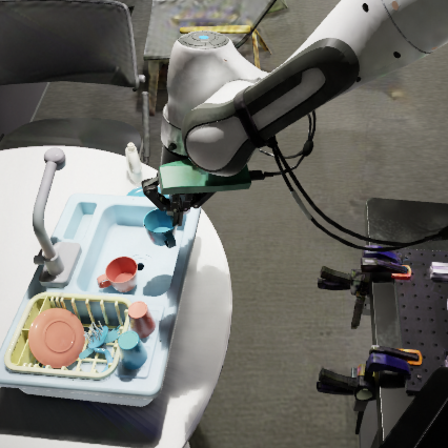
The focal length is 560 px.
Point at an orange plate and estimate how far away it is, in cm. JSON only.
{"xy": [45, 334], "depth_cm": 91.4}
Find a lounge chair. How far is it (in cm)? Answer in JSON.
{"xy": [235, 31], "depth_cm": 268.0}
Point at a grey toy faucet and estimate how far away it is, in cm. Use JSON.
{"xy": [60, 272], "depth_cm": 97.9}
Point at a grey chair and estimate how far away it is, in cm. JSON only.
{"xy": [43, 52], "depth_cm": 171.9}
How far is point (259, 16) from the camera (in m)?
2.697
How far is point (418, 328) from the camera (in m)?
1.056
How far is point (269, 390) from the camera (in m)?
2.002
